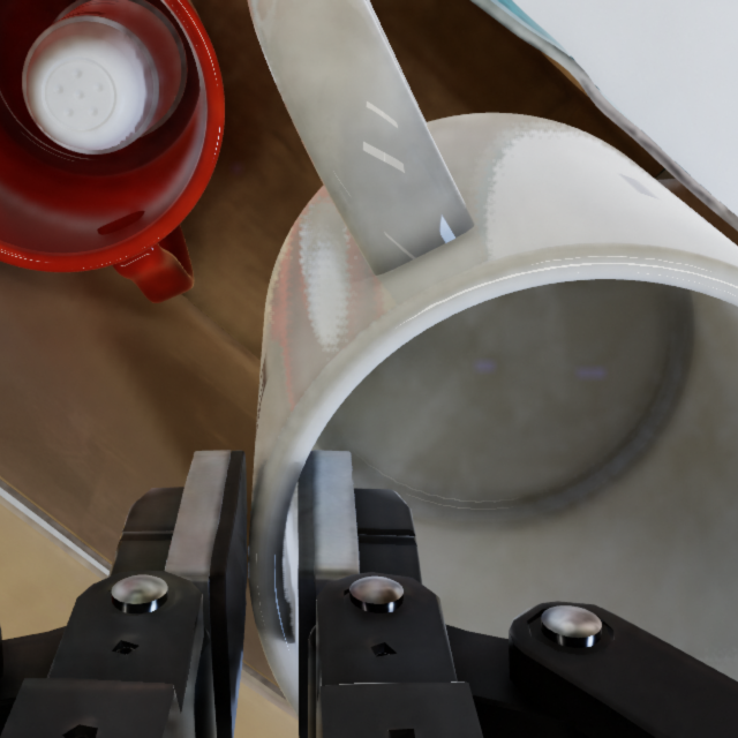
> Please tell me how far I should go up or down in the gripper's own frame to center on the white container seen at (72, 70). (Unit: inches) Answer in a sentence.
Shift 1.2 inches up to line up.
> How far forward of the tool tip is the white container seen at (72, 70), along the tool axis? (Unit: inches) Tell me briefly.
8.0 inches or so.
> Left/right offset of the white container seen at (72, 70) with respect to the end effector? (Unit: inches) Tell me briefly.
2.3 inches to the left, more or less.
